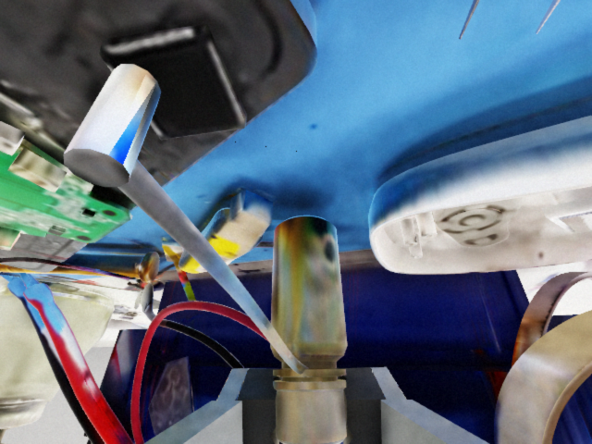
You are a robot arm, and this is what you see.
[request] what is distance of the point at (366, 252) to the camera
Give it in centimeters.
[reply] 14.2 cm
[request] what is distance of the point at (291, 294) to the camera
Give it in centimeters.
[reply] 7.3 cm
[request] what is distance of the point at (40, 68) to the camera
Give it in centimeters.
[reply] 4.2 cm
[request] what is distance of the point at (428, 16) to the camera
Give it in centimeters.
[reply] 4.6 cm
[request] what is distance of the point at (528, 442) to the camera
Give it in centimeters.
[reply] 8.1 cm
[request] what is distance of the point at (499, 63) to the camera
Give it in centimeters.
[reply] 5.3 cm
